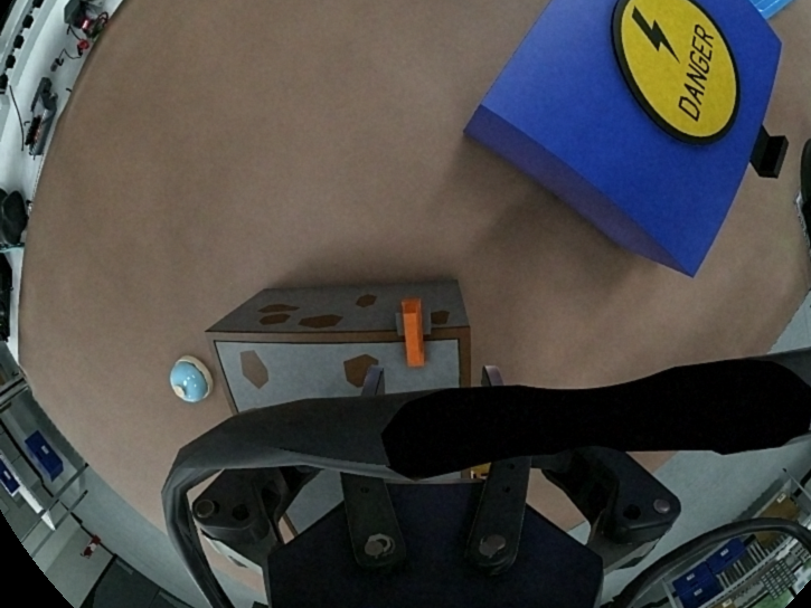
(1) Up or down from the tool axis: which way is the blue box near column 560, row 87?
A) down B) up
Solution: B
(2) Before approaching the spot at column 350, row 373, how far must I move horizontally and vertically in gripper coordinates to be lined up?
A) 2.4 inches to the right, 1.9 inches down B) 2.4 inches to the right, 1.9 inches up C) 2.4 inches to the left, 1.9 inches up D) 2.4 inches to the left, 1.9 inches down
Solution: D
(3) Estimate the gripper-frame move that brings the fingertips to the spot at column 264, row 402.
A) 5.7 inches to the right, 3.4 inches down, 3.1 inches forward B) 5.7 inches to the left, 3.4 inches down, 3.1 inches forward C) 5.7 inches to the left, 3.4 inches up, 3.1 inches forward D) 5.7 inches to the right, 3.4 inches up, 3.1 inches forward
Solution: B
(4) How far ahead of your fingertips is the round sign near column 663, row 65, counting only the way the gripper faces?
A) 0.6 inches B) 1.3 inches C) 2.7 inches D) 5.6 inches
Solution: C
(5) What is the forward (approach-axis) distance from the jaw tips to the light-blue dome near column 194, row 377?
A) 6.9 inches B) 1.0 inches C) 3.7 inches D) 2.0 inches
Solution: A
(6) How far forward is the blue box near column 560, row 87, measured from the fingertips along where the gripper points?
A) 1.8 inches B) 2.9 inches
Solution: B
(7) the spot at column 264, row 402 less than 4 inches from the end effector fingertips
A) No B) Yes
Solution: A
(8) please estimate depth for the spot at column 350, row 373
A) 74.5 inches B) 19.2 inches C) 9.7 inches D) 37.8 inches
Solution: C
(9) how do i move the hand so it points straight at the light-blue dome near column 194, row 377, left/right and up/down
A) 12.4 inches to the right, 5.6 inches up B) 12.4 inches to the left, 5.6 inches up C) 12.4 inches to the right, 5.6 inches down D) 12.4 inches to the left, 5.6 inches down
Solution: D
